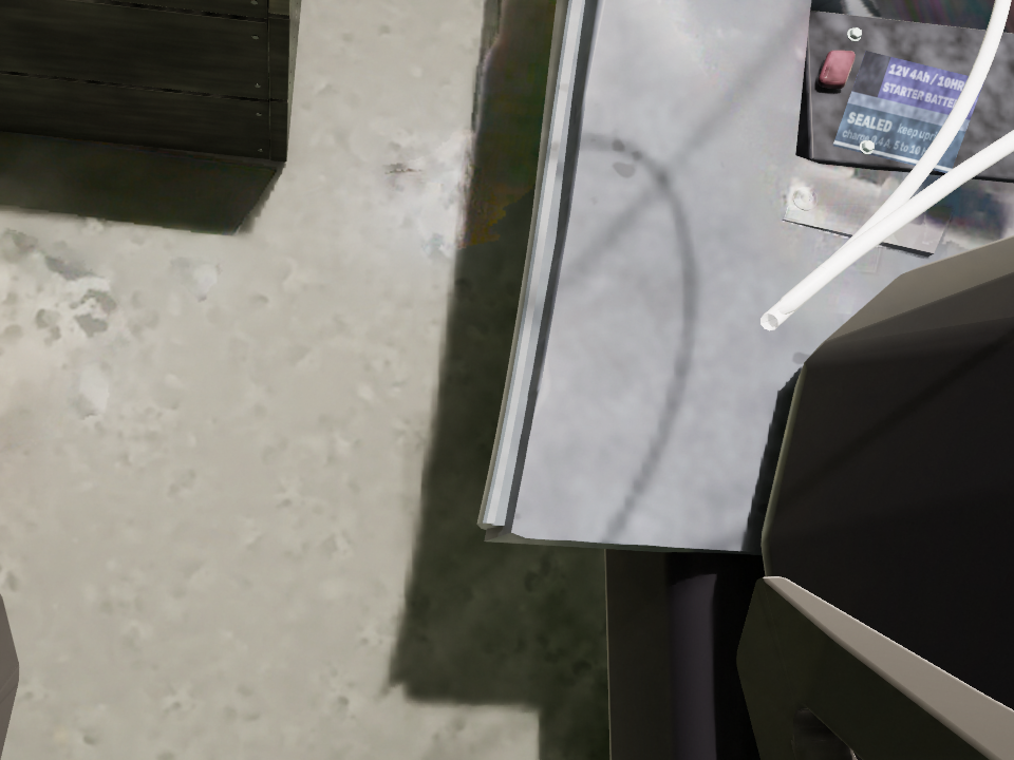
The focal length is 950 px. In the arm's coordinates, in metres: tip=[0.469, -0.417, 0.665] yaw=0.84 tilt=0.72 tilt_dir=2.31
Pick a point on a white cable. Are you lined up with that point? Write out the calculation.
White cable: at (946, 184)
Where the gripper would land if lowered vertically: (292, 574)
Offset right in the image ≈ 0.119 m
Offset up in the image ≈ 0.083 m
Image right, in the arm's axes = (cos(yaw), sin(yaw)) = (cos(0.84), sin(0.84)) = (0.667, 0.745)
Image up, in the arm's axes = (-sin(yaw), cos(yaw)) = (-0.745, 0.667)
Move = offset right × image right + offset up × image up = 0.119 × (0.667, 0.745) + 0.083 × (-0.745, 0.667) = (0.018, 0.144) m
New position = tip + move = (0.469, -0.417) + (0.018, 0.144) = (0.487, -0.273) m
Distance to move = √(0.018² + 0.144²) = 0.145 m
Lined up (within 0.02 m)? 0.145 ≥ 0.02, so no
